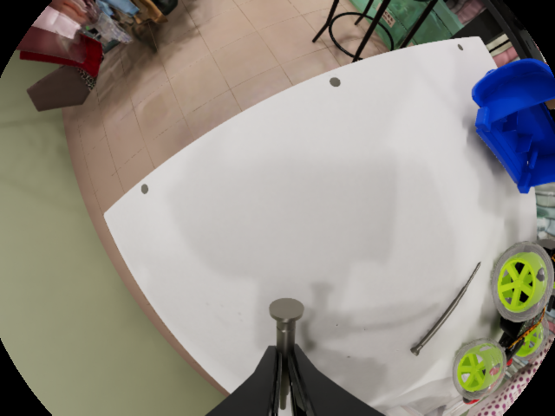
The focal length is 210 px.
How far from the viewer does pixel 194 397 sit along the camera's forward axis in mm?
1119

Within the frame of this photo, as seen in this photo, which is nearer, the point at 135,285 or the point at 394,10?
the point at 394,10

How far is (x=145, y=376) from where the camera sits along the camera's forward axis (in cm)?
91.3

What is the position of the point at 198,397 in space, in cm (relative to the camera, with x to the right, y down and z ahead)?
(-64.9, 155.0, 114.6)

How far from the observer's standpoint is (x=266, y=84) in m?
1.021

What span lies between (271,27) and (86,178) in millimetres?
1719

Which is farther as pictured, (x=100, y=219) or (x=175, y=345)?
(x=175, y=345)

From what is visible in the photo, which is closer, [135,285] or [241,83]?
[241,83]

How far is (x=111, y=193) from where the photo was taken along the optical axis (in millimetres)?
1165

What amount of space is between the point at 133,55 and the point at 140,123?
614 mm

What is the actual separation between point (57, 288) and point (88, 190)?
2.609 ft

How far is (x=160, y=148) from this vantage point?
110.3cm

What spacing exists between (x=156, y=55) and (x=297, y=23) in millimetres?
964

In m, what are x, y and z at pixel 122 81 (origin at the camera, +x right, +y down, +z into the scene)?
(-1.130, -0.928, 1.050)

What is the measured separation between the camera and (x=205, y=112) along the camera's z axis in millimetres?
1060

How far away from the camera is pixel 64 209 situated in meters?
0.981

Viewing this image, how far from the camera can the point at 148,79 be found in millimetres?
1043
